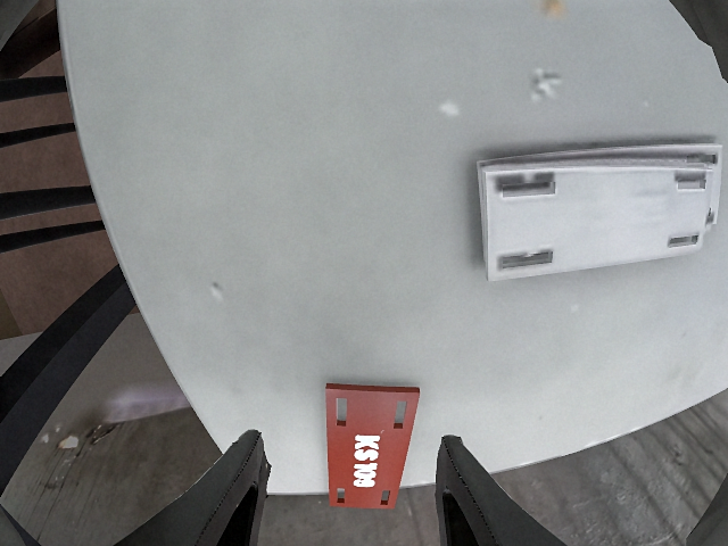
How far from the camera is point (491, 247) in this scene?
8.0cm

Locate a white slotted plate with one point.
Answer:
(605, 218)

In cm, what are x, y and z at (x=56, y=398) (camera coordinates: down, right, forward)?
(12.3, -30.1, 25.0)

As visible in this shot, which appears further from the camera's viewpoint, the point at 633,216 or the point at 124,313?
the point at 124,313

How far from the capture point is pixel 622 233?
77mm

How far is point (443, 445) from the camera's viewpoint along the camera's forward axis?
0.089m

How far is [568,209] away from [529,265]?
0.017 meters

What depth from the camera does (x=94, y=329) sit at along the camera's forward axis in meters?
0.333

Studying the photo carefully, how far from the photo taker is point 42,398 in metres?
0.228

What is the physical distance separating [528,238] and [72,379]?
416 mm

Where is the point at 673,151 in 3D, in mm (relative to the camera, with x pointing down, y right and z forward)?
(-33, 84, 69)

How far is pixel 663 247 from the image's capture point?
7.8 cm

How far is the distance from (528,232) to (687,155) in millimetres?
58

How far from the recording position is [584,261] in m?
0.081

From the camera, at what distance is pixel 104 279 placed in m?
0.405

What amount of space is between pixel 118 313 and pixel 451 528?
1.518ft

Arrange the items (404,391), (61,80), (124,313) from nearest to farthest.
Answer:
(404,391) < (61,80) < (124,313)

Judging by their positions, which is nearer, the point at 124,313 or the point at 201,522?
the point at 201,522
